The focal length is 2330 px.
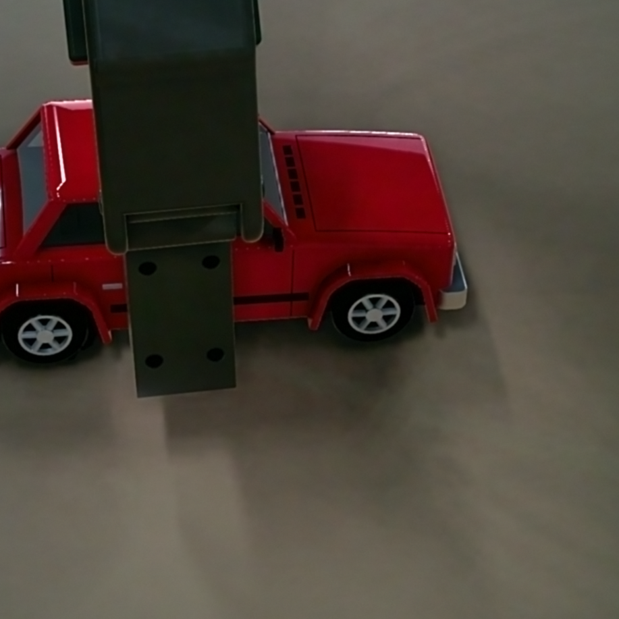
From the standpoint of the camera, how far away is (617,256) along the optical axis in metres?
0.526

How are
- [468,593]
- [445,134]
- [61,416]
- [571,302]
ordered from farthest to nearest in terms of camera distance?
[445,134] → [571,302] → [61,416] → [468,593]

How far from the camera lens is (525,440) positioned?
18.94 inches

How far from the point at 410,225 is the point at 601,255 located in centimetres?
5.7

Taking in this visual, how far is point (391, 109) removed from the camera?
0.564m

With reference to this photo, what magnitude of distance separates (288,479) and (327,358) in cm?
3.7

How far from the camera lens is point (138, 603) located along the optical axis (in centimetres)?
44.5

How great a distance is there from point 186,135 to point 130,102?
0.011 metres

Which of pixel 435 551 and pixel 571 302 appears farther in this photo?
pixel 571 302

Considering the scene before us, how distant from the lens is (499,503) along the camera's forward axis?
0.468 metres

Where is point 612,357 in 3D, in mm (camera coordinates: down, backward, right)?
(10, -501, 65)

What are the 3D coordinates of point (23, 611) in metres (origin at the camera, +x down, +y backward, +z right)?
(0.057, -0.442, -0.054)

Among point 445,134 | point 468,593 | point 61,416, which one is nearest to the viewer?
point 468,593

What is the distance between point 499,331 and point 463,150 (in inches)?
2.52

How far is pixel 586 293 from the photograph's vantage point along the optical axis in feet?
1.693

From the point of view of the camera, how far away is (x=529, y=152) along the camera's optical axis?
1.815 ft

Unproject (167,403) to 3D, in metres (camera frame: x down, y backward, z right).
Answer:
(0.020, -0.486, -0.030)

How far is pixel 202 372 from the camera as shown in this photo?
458 millimetres

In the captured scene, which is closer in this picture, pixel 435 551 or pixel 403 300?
pixel 435 551

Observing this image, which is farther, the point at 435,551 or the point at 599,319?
the point at 599,319

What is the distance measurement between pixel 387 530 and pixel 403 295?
56mm

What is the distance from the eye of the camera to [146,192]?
15.40 inches
